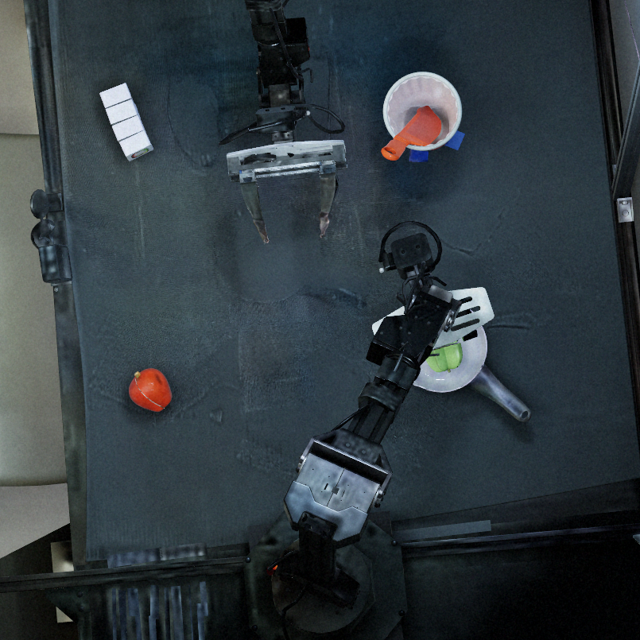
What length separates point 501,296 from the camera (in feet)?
11.683

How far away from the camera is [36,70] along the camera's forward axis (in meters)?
3.642

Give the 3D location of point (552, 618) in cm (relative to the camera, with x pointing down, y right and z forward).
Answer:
(38.4, 29.8, 350.8)

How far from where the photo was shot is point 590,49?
3592 mm

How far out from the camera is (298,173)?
11.411 feet

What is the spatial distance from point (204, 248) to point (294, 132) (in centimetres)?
23.1

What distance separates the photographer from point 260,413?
3.565 meters

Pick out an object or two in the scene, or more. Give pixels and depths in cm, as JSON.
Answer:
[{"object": "red fruit", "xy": [157, 393], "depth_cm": 353.1}]

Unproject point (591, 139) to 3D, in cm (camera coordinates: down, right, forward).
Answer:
(-23.6, 35.6, 357.8)

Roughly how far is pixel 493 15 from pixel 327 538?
2.844ft

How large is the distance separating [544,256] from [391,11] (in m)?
0.385

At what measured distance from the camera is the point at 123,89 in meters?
3.591

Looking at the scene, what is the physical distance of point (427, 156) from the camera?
141.33 inches

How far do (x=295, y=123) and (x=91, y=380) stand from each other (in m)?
0.459

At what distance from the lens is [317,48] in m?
3.618
